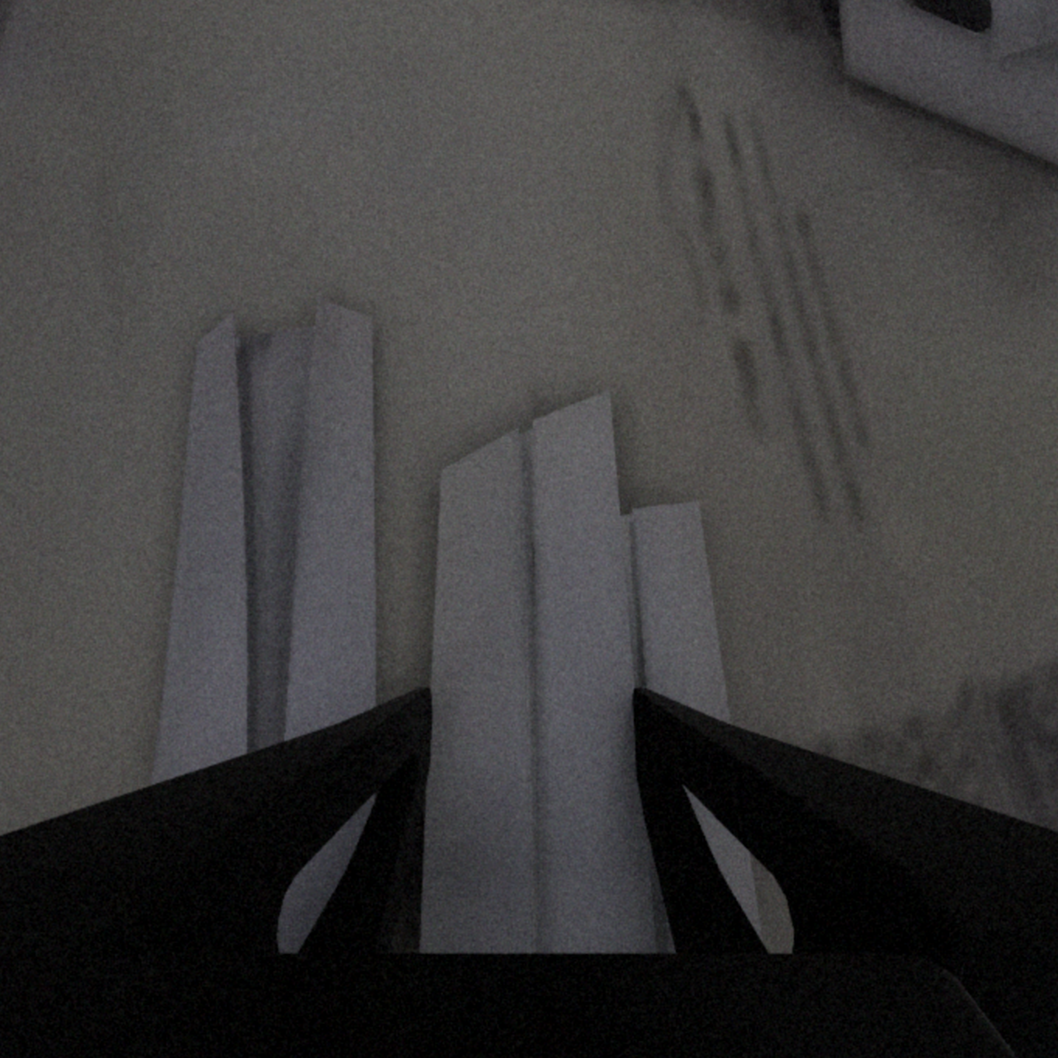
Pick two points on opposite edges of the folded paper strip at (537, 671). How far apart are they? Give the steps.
Physical size ≈ 4.5 cm
Opposite edges: (432, 671), (633, 671)
Size in the image = 633 − 432 = 201 px
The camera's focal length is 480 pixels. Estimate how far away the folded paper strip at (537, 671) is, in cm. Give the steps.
Distance from the camera = focal length × physical size / size in the image = 480 × 4.5 / 201 = 10.7 cm
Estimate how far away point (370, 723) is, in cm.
7.4
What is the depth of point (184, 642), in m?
0.11
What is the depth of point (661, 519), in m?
0.13
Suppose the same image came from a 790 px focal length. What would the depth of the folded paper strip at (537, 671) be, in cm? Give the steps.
Distance from the camera = focal length × physical size / size in the image = 790 × 4.5 / 201 = 17.7 cm
